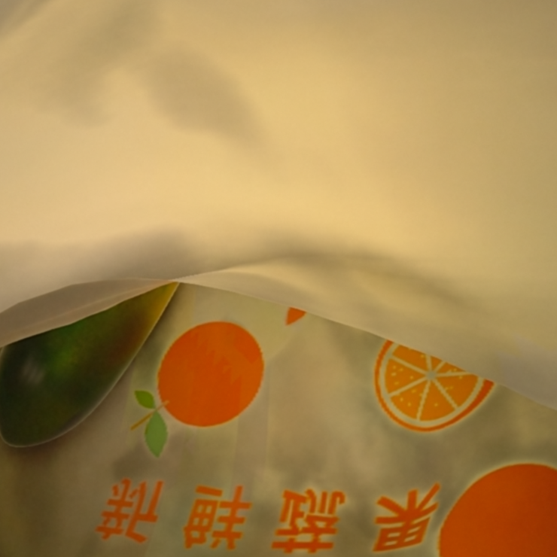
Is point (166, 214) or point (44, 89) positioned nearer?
point (166, 214)

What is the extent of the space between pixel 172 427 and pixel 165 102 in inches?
7.23

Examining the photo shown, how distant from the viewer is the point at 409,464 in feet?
0.906

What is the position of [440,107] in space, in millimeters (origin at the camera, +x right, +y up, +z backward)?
(26, 27, -129)

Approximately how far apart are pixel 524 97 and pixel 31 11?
123 millimetres

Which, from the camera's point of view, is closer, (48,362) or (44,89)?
(44,89)

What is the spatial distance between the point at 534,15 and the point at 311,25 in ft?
0.125

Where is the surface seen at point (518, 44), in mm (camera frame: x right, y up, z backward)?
(38, 37, -129)

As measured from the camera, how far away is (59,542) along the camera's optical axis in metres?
0.276

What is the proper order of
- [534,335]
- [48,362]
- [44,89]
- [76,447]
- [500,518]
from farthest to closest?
[76,447] > [48,362] > [500,518] > [44,89] > [534,335]

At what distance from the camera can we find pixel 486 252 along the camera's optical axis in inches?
4.83

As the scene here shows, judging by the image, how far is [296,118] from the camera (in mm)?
136

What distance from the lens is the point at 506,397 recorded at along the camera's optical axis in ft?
0.877

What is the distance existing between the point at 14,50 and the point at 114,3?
0.089ft

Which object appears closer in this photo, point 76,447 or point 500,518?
point 500,518

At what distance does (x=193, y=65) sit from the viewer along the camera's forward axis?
0.147m

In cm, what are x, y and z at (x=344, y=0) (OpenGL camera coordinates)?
(1.2, 5.2, -15.1)

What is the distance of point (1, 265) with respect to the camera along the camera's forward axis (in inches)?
5.91

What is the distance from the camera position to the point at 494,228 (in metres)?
0.123

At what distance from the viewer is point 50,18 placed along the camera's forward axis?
0.182 metres

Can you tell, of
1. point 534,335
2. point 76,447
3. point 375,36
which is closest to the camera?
point 534,335

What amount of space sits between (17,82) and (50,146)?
0.027 meters

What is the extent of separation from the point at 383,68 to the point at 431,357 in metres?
0.173
